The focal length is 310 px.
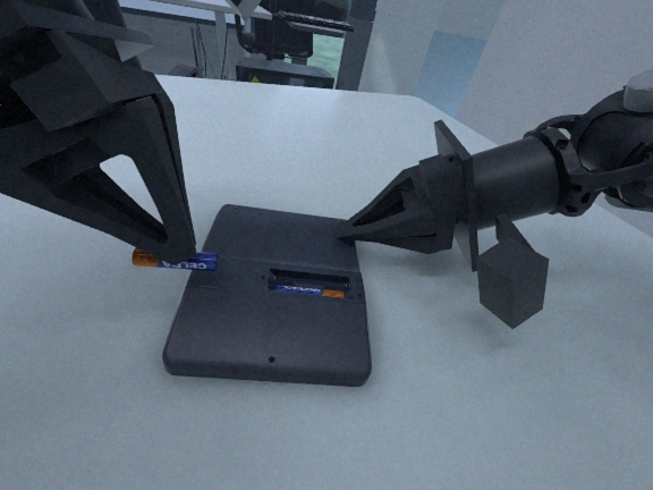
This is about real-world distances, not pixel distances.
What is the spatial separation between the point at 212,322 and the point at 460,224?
19.1cm

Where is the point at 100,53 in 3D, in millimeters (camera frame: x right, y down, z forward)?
(-83, -70, 114)

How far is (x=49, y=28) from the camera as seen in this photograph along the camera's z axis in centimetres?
8.7

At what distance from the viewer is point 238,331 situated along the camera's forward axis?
17.6 cm

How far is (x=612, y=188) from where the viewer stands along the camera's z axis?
225 mm

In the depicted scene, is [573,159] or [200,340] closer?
[200,340]

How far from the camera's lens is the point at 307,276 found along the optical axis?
0.702ft

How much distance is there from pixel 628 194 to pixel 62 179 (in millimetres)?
318

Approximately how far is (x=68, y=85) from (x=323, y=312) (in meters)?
0.150

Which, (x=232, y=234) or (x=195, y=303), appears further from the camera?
(x=232, y=234)

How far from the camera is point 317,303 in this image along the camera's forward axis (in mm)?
188

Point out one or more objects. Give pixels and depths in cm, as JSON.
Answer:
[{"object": "dark grey calculator", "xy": [243, 295], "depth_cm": 18.2}]

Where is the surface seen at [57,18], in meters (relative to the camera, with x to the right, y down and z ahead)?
(-0.080, -0.067, 0.092)

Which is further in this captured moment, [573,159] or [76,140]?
[573,159]

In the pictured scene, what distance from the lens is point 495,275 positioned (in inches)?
6.47

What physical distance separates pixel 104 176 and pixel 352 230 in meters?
0.166

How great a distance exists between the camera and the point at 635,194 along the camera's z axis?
8.19 inches

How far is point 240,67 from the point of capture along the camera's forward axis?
1.567 m
